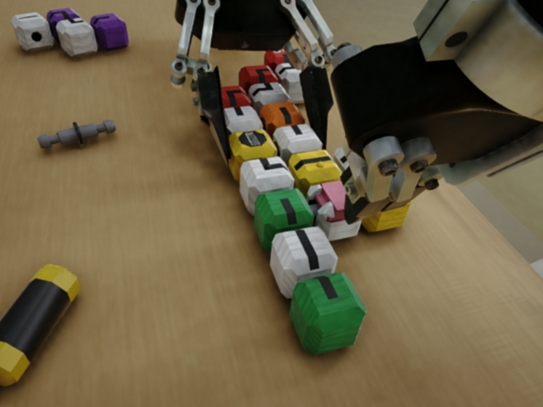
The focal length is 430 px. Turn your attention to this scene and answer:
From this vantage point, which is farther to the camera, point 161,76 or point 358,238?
point 161,76

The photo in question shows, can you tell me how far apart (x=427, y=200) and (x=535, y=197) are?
1449 millimetres

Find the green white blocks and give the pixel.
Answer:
(324, 319)

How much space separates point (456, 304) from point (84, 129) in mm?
267

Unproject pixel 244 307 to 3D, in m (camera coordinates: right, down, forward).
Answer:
(-0.014, 0.053, 0.220)

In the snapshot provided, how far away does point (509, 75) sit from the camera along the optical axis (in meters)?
0.094

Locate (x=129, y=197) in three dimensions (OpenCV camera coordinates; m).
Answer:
(-0.091, -0.004, 0.275)

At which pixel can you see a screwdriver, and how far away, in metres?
[42, 307], 0.192 metres

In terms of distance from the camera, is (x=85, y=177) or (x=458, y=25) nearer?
(x=458, y=25)

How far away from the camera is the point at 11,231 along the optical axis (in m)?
0.248

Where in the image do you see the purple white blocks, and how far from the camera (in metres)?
[30,30], 0.405 metres

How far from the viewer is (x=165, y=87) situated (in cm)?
38.6

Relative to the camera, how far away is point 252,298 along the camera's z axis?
0.224 meters

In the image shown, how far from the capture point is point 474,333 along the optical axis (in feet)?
0.709

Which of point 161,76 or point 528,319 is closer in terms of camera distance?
point 528,319

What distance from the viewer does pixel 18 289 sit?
0.219 m

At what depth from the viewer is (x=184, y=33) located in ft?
0.901

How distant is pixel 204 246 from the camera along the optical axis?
0.816 ft

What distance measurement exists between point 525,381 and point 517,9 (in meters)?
0.180

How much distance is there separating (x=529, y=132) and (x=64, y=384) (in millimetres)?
206
